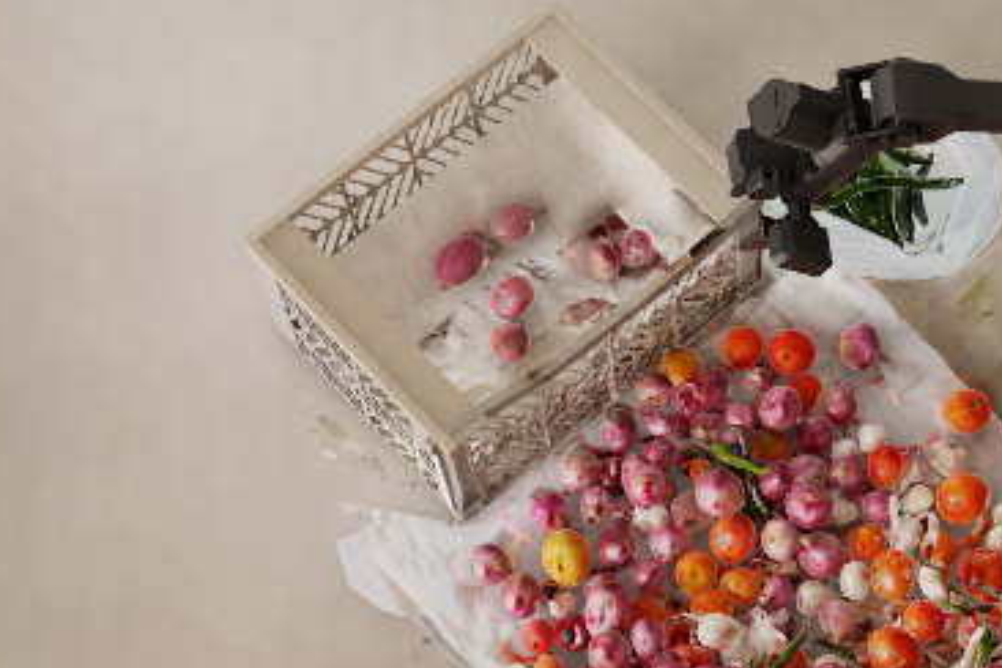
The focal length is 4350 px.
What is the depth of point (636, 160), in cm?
452.4
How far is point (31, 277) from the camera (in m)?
4.565
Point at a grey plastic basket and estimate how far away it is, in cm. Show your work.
Pixel: (357, 318)
Edge pixels: (339, 392), (678, 117)
Apparent size = √((678 - 339)² + (392 - 117)²) = 437 px
Actual size ≈ 44.5 cm
Depth = focal length × actual size / apparent size = 4350 × 44.5 / 437 = 443.0 cm
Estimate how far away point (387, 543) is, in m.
4.413
